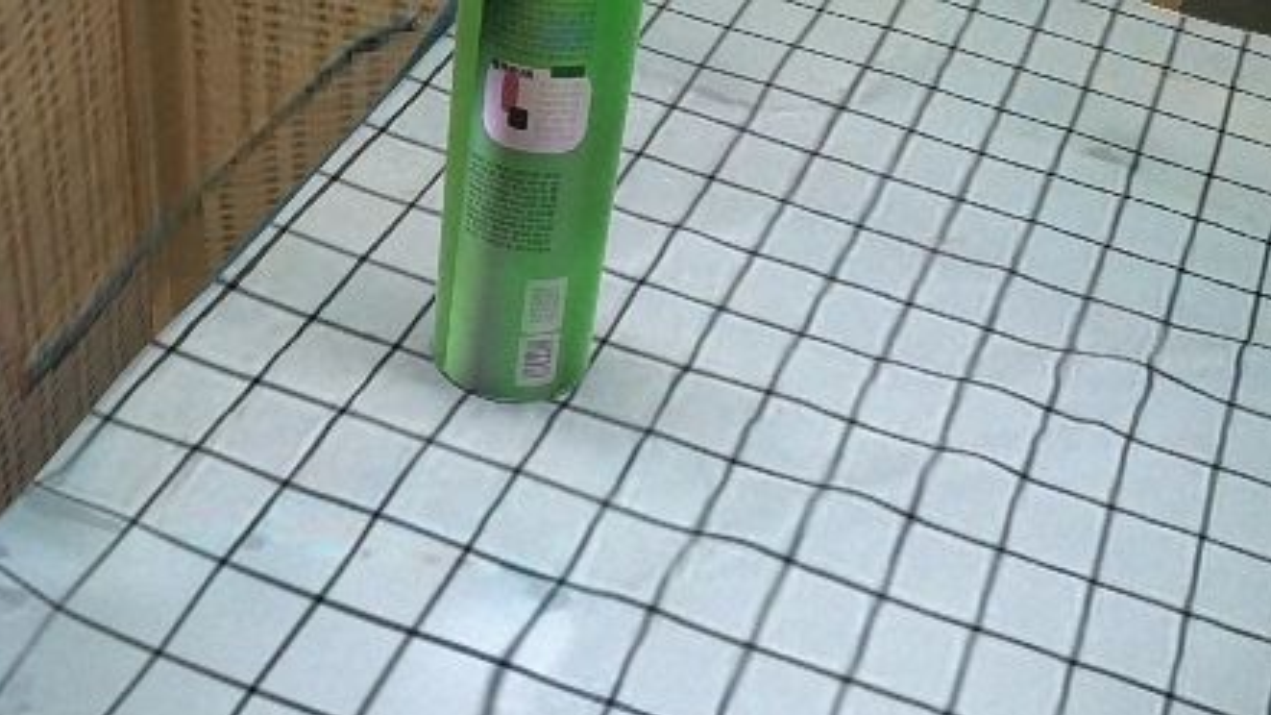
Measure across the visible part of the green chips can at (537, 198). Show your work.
Actual span: about 6.6 cm
Opposite edges: (444, 191), (613, 205)
Span in pixels = sqrt((613 - 444)^2 + (205 - 191)^2) = 170 px
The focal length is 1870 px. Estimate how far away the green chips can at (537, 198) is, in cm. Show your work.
Depth = focal length * actual span / span in pixels = 1870 * 6.6 / 170 = 72.6 cm
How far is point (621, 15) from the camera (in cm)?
66.7
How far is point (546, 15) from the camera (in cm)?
65.4
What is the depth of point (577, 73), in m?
0.673
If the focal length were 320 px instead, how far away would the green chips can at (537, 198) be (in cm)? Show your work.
Depth = focal length * actual span / span in pixels = 320 * 6.6 / 170 = 12.4 cm
